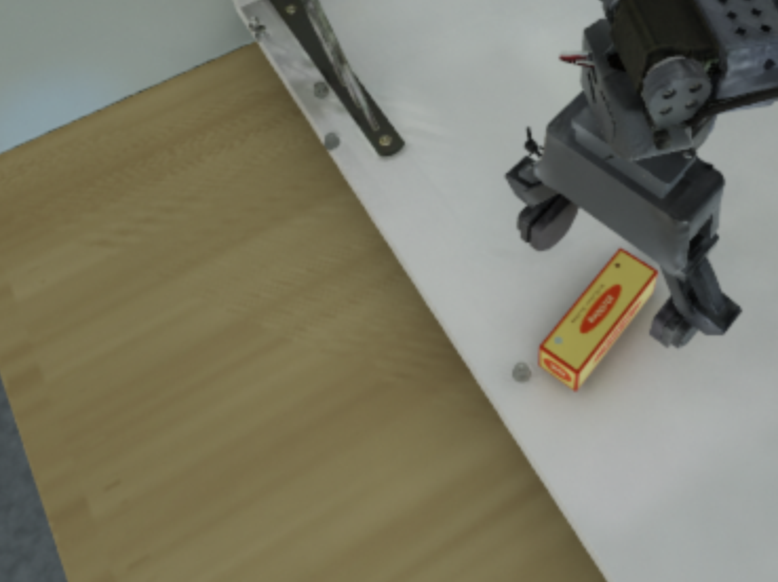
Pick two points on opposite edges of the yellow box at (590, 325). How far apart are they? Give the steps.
Physical size ≈ 8.4 cm
Opposite edges: (553, 375), (641, 261)
Apparent size = √((641 − 553)² + (375 − 261)²) = 144 px
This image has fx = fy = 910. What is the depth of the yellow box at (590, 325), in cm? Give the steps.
Depth = focal length × physical size / apparent size = 910 × 8.4 / 144 = 53.1 cm
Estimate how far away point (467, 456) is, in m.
0.52
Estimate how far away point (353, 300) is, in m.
0.58
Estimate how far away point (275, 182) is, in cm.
63.4
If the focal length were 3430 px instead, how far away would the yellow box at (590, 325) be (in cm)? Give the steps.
Depth = focal length × physical size / apparent size = 3430 × 8.4 / 144 = 200.1 cm
